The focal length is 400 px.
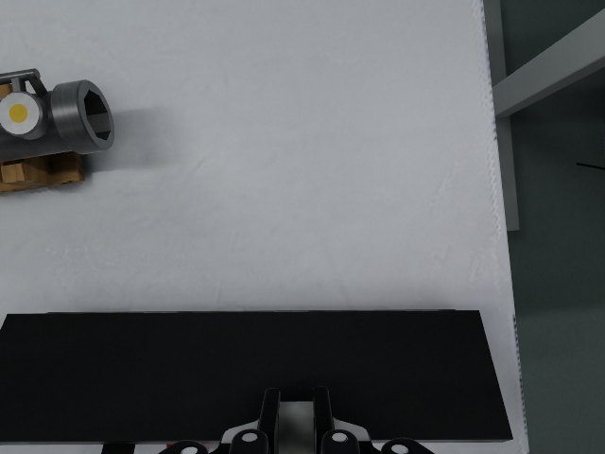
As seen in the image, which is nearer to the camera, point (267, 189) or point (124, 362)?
point (124, 362)

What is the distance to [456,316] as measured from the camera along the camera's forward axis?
21.4cm

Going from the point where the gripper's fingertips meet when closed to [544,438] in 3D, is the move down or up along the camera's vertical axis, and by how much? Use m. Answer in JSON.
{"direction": "down", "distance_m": 0.472}

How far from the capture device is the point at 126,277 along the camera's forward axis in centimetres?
25.2

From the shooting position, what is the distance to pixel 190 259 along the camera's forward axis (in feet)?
0.82

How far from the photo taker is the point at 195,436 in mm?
183

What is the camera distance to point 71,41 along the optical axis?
0.25 meters

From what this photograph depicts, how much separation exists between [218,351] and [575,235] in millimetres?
1117

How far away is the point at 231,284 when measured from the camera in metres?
0.25

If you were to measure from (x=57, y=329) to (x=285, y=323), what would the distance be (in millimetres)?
121

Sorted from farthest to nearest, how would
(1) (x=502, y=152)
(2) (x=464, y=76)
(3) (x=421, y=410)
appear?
1. (1) (x=502, y=152)
2. (2) (x=464, y=76)
3. (3) (x=421, y=410)

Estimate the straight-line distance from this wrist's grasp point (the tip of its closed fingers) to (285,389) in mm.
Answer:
20

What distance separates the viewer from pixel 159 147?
0.821ft

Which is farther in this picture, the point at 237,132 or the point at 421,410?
the point at 237,132

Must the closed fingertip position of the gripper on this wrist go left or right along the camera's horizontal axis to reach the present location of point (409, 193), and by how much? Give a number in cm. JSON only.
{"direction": "right", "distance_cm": 7.0}

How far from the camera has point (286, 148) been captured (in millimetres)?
250

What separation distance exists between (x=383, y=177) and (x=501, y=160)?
34.66 inches

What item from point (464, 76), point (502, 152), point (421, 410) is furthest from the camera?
point (502, 152)

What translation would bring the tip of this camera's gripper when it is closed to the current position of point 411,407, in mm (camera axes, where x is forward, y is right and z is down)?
(14, 54, 6)

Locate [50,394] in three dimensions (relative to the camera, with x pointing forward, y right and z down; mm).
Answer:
(193, -122, 81)

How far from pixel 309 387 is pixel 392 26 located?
21.6 cm

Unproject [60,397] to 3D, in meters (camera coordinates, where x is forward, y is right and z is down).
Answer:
(0.193, -0.116, 0.082)

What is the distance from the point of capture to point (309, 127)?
0.25 meters

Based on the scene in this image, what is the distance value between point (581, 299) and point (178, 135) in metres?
1.15

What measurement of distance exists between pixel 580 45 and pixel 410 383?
0.73 metres

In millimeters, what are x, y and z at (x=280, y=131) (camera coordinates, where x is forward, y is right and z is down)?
(250, -14, -59)

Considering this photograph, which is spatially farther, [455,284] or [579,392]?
[579,392]
